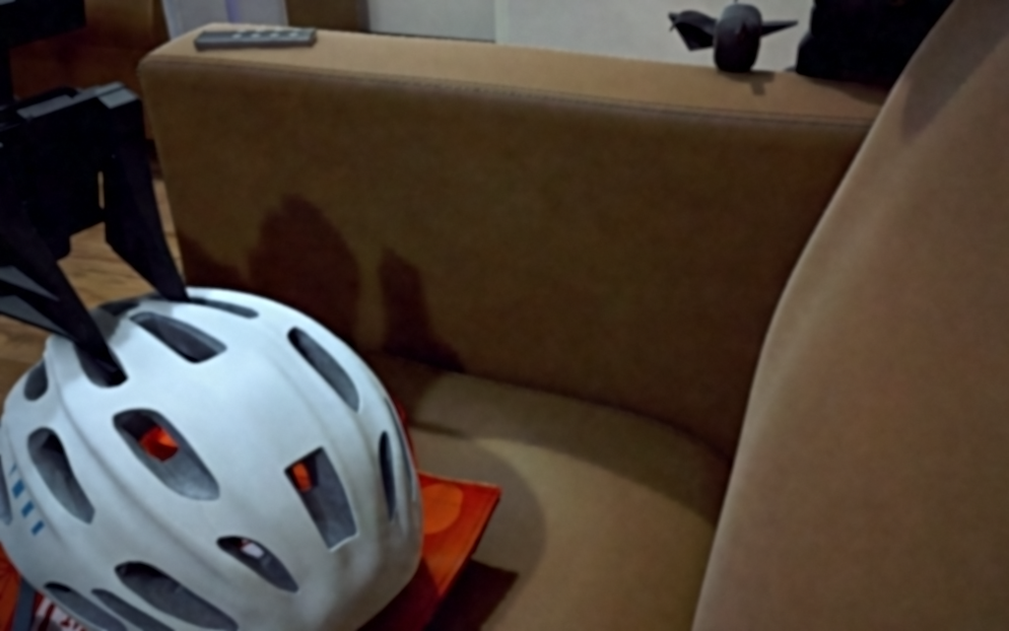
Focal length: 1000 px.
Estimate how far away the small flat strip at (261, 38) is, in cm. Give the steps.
Real size ≈ 9.4 cm
Endpoints: (194, 40), (314, 37)
Apparent size = √((314 − 194)² + (40 − 37)²) = 120 px
Depth = focal length × real size ÷ apparent size = 1000 × 9.4 ÷ 120 = 78.3 cm
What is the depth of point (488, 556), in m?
0.67
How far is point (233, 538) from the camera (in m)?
0.62
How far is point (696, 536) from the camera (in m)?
0.70
